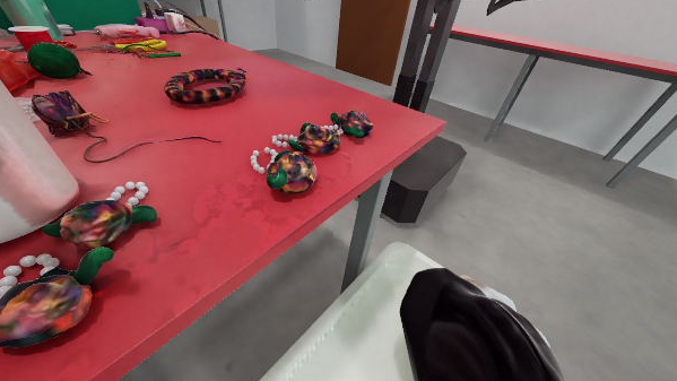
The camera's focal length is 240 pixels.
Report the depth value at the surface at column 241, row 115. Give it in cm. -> 36.5 cm
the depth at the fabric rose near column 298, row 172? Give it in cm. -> 23.2 cm
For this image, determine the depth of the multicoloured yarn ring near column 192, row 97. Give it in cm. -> 35.7 cm
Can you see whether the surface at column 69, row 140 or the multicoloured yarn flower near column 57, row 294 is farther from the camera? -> the surface at column 69, row 140
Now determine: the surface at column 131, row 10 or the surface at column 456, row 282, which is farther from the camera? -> the surface at column 131, row 10
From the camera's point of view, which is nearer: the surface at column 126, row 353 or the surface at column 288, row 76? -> the surface at column 126, row 353
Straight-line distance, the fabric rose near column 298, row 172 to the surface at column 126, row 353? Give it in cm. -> 16.3 cm
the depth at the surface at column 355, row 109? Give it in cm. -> 43.1 cm
